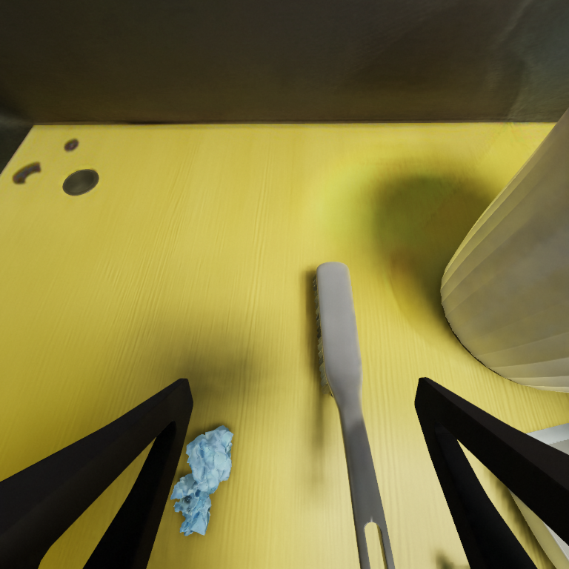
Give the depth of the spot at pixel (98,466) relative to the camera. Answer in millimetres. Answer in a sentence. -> The camera sees the spot at pixel (98,466) at a depth of 60 millimetres.
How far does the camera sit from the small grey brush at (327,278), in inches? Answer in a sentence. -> The small grey brush at (327,278) has a depth from the camera of 11.1 inches.
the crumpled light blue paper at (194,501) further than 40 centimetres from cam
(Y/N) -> N
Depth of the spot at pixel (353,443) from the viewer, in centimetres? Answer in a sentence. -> Measured from the camera, the spot at pixel (353,443) is 20.3 centimetres away.
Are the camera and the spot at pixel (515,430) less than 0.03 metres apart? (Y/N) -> N
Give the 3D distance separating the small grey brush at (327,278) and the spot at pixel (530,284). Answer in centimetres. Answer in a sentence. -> The real-world distance between the small grey brush at (327,278) and the spot at pixel (530,284) is approximately 15.8 centimetres.
